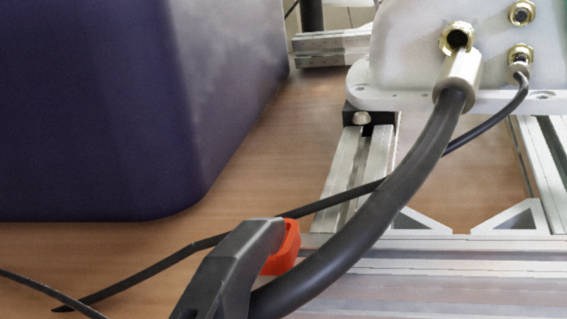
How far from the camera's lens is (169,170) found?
0.422m

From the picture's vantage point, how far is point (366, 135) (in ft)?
1.478

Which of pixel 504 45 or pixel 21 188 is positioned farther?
pixel 21 188

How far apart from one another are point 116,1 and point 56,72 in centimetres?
6.5

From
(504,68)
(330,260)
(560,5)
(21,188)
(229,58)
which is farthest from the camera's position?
(229,58)

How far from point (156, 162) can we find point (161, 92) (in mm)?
50

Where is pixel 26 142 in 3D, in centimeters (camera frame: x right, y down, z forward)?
(-18.2, -1.2, 42.0)

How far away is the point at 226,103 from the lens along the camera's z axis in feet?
1.642

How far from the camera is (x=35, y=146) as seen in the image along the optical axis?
0.420 m

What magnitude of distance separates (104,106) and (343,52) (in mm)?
401

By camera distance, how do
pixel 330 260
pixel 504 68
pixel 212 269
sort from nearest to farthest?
1. pixel 212 269
2. pixel 330 260
3. pixel 504 68

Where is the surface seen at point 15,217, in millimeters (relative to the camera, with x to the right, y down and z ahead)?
(-207, 44, 456)

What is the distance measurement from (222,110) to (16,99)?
0.157 metres

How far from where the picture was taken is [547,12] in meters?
0.385

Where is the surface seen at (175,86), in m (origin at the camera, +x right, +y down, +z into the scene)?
(-0.075, -0.050, 0.410)

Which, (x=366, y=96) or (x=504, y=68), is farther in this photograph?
(x=366, y=96)

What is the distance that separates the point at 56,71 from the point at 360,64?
25.4 centimetres

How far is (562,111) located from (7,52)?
0.366 metres

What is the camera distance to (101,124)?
399mm

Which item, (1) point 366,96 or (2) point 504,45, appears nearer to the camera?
(2) point 504,45

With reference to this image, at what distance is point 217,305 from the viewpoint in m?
0.213

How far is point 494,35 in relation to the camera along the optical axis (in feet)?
1.326

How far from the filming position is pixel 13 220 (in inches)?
18.06
